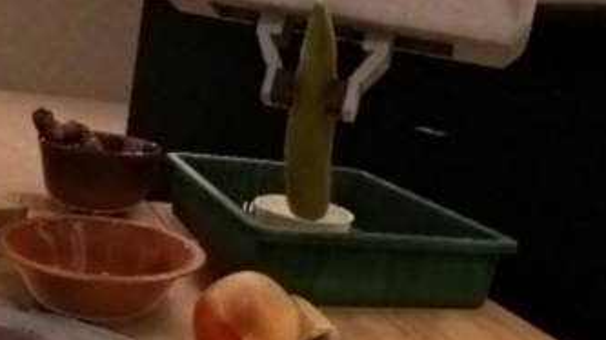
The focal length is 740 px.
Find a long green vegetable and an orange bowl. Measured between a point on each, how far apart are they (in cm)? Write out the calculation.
Long green vegetable: at (319, 60), depth ≈ 37.1 cm
Orange bowl: at (121, 273), depth ≈ 62.5 cm
Offset in the image plane ≈ 19.3 cm
Depth offset = 62.5 - 37.1 = 25.4 cm
Distance = √(offset in the image plane² + depth offset²) = √(19.3² + 25.4²) = 31.9 cm
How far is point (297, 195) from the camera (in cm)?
44.9
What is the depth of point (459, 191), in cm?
109.2
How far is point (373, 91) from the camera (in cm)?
132.2
